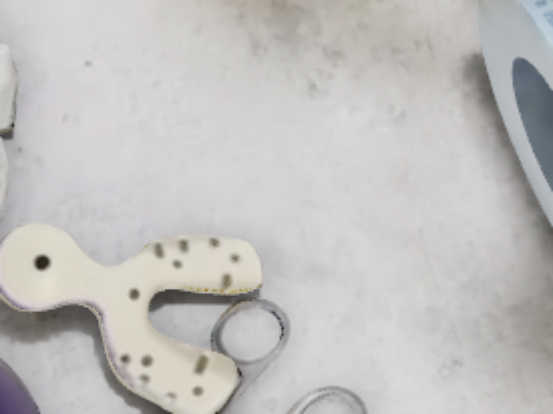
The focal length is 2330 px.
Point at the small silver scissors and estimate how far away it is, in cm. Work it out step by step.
Position in the image: (248, 370)
Endpoints: (213, 327), (262, 373)
Size in the image = √((262 - 213)² + (373 - 327)²) = 67 px
True size ≈ 2.6 cm
Distance from the camera = focal length · true size / size in the image = 2330 · 2.6 / 67 = 90.4 cm
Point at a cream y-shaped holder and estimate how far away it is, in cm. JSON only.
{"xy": [31, 282], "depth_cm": 84.8}
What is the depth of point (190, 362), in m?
0.868
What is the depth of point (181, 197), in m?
0.910
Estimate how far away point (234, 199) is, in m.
0.911
